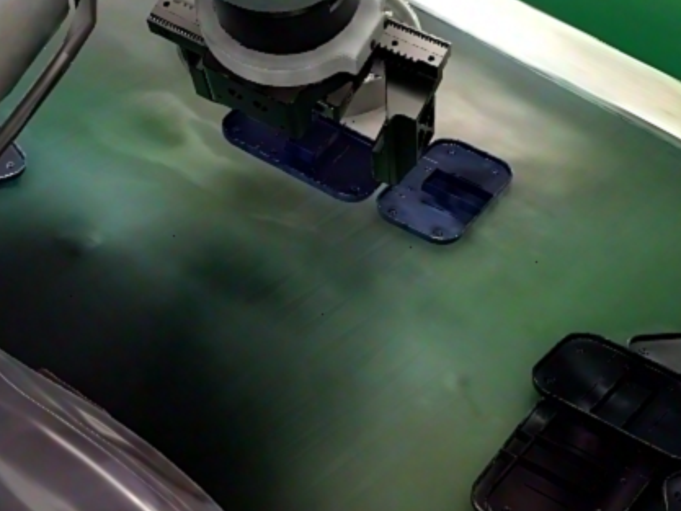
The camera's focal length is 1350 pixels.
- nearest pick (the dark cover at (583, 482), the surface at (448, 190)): The dark cover at (583, 482)
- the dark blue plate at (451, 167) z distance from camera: 60.6cm
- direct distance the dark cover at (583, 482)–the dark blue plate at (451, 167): 18.5cm
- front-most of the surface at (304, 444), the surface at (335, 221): The surface at (304, 444)
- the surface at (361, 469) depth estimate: 47.1cm
